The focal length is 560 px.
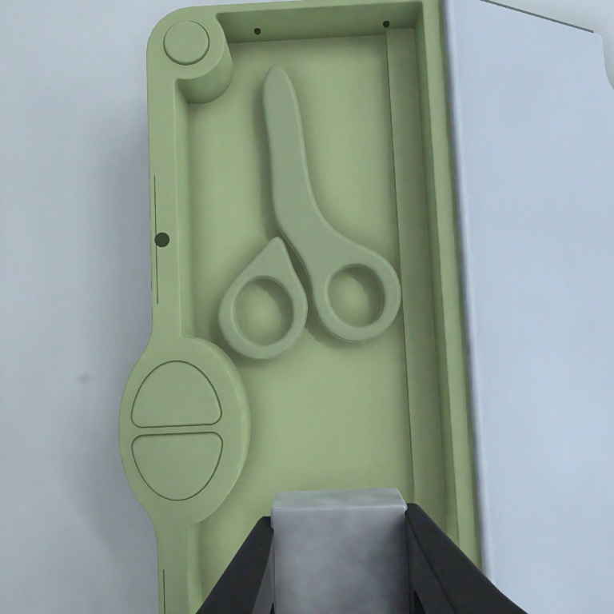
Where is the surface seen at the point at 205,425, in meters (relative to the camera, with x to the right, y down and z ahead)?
(-0.029, 0.034, 0.158)

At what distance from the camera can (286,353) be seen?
17.7 centimetres

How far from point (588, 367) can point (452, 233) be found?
0.06 meters

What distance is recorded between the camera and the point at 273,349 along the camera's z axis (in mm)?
170

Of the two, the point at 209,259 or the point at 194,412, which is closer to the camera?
the point at 194,412

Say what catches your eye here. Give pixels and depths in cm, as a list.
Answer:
- green scissors (280, 103): 17.6 cm

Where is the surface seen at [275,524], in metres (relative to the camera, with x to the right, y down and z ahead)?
(-0.006, 0.039, 0.100)

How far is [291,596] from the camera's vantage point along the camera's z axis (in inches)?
3.90

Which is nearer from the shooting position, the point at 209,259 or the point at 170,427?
the point at 170,427

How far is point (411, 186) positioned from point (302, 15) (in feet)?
0.20

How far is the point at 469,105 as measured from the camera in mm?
167

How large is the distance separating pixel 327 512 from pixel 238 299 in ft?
0.30

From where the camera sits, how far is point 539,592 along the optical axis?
159mm

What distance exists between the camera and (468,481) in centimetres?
15.6

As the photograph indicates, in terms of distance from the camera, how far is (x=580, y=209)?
7.18 inches

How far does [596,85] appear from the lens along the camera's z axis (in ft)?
0.63
